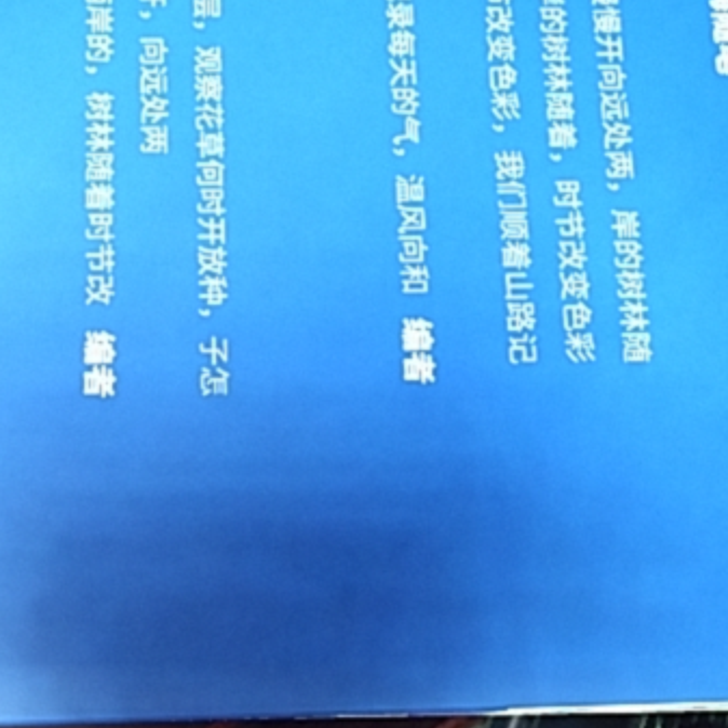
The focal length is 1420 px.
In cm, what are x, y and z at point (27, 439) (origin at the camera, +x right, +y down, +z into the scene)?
(-3.5, 0.8, 14.4)

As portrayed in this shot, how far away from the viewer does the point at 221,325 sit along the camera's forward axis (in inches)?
5.88

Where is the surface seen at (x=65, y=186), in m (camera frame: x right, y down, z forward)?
(-0.032, -0.019, 0.152)

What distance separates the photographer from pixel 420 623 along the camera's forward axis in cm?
14.3

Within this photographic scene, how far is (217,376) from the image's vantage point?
0.485 ft

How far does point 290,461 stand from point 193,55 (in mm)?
47

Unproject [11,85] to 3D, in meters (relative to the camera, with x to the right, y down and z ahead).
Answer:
(-0.039, -0.031, 0.154)

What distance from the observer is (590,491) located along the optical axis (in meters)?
0.149

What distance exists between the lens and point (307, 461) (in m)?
0.146

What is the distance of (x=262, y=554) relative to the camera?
0.143 meters

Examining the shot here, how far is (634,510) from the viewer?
14.9cm

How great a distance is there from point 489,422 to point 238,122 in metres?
0.043

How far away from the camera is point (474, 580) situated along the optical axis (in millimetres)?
145

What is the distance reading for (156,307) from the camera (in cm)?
14.9
